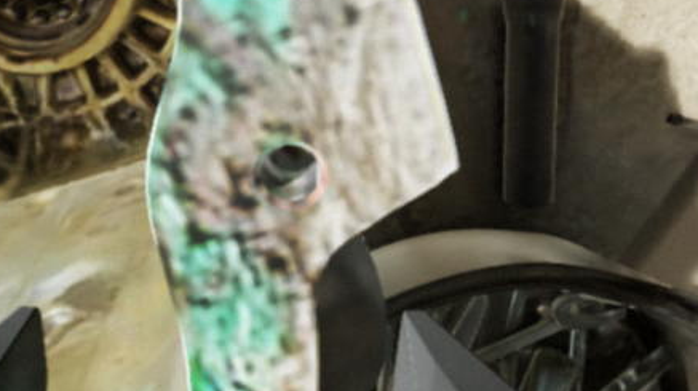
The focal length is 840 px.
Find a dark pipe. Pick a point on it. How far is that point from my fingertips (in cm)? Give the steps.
Where the fingertips would meet: pixel (221, 343), depth ≈ 11.5 cm
Dark pipe: pixel (527, 85), depth ≈ 50.5 cm
Forward = object depth - fingertip depth = 50.5 - 11.5 = 39.0 cm
Right of the fingertips ≈ 17.7 cm
Down from the fingertips ≈ -4.4 cm
Total distance = sqrt(forward^2 + right^2 + down^2) = sqrt(39.0^2 + 17.7^2 + (-4.4)^2) = 43.1 cm
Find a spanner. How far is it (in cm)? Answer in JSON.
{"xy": [561, 302], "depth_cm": 45.7}
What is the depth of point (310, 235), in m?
0.094
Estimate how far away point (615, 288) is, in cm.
41.5
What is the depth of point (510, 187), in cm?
53.2
